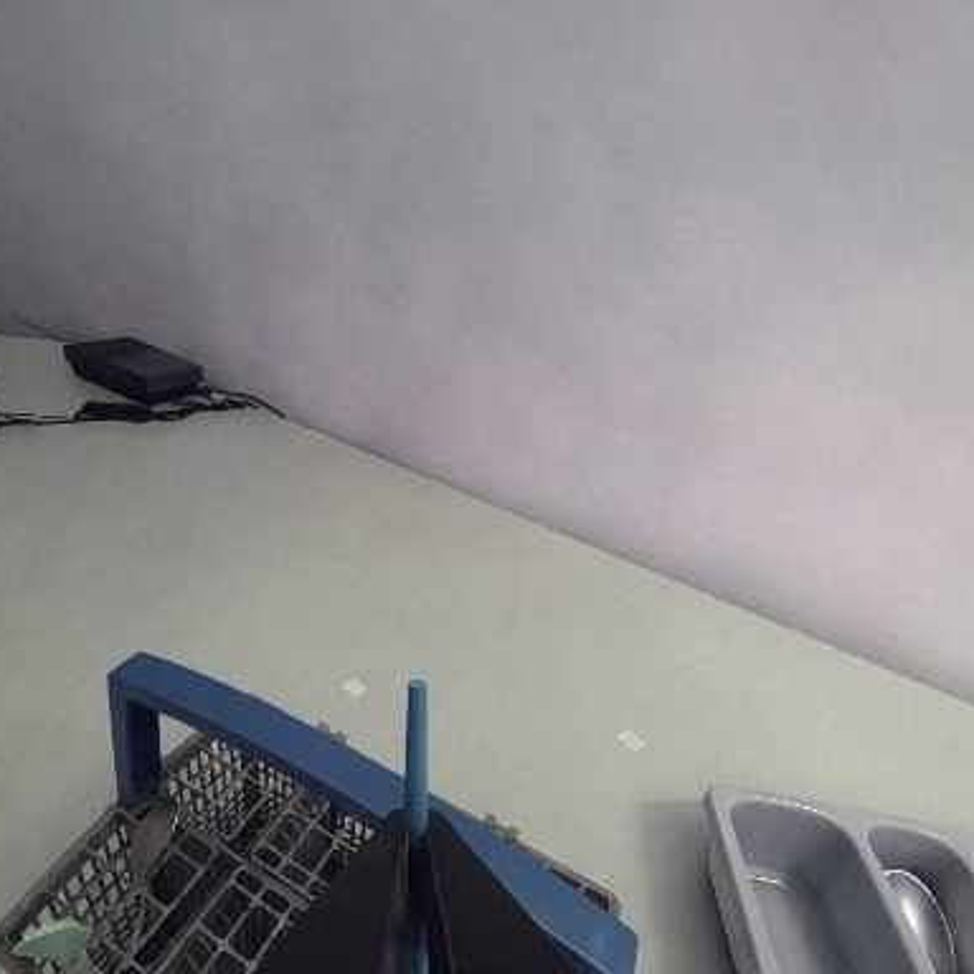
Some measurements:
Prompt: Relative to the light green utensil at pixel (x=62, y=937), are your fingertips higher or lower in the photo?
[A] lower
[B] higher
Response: [B]

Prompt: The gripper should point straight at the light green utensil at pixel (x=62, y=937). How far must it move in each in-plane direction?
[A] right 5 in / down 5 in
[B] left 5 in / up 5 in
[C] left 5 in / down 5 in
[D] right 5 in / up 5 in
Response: [C]

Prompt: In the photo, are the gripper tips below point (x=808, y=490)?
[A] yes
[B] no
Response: [A]

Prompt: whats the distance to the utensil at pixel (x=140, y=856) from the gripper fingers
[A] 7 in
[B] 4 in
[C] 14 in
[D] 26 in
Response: [A]

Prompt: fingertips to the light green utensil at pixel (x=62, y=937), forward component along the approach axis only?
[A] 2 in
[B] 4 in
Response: [B]

